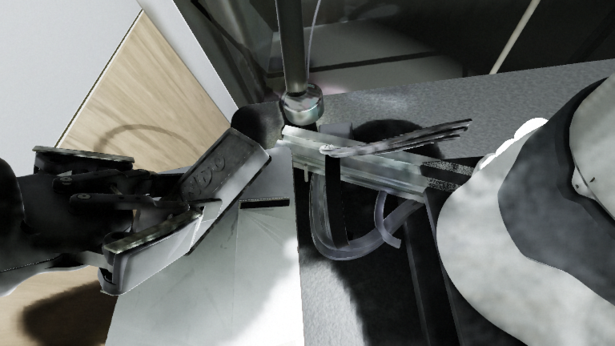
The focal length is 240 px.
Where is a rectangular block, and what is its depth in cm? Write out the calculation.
Location: (227, 170)
Edges: (189, 168), (230, 208)
Size in pixels = √((230 − 189)² + (208 − 168)²) = 57 px
Physical size ≈ 5.8 cm
Depth = focal length × physical size / size in pixels = 240 × 5.8 / 57 = 24.4 cm
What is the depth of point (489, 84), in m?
0.392
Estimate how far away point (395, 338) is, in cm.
25.3
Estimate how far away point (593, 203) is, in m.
0.093
